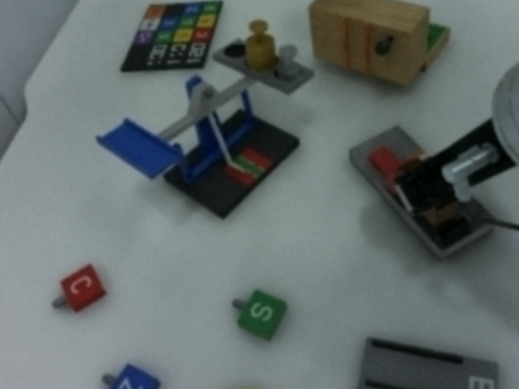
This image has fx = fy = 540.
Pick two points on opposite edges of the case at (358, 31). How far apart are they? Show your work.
True size ≈ 13.0 cm
Endpoints: (309, 19), (440, 51)
Size in pixels = √((440 − 309)² + (51 − 19)²) = 135 px
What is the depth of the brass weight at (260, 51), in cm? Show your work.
True size ≈ 4.0 cm
Endpoints: (258, 19), (262, 70)
Size in pixels = √((262 − 258)² + (70 − 19)²) = 51 px
Distance from the camera = focal length × true size ÷ size in pixels = 540 × 4.0 ÷ 51 = 42.4 cm
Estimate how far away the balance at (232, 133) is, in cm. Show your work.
True size ≈ 9.7 cm
Endpoints: (186, 87), (271, 172)
Size in pixels = √((271 − 186)² + (172 − 87)²) = 120 px
Distance from the camera = focal length × true size ÷ size in pixels = 540 × 9.7 ÷ 120 = 43.6 cm
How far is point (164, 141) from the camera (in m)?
0.381
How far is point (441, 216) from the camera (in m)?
0.357
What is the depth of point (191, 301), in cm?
37.9
